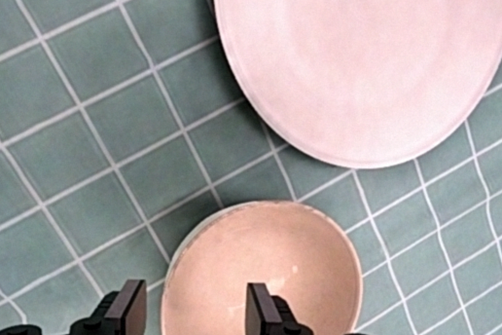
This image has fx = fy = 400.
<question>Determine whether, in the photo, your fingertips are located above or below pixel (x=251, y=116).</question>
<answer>In the photo, the fingertips are below pixel (x=251, y=116).</answer>
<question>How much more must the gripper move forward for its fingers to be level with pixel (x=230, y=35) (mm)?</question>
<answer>91 mm in the pointing direction.</answer>
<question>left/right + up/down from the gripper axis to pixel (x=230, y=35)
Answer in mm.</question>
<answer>The in-plane displacement from the gripper axis to pixel (x=230, y=35) amounts to 17 mm to the right and 121 mm up.</answer>
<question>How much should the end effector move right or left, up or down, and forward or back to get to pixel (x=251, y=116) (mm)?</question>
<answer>About 32 mm to the right, 79 mm up and 114 mm forward.</answer>
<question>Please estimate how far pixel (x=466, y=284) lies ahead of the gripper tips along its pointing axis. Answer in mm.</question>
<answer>162 mm or so.</answer>
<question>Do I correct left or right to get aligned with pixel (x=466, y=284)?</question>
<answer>For pixel (x=466, y=284), it's right.</answer>
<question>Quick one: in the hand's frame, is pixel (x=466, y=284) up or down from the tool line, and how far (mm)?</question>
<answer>The up/down move of the end effector in its own frame that lines it up with pixel (x=466, y=284) is 53 mm down.</answer>
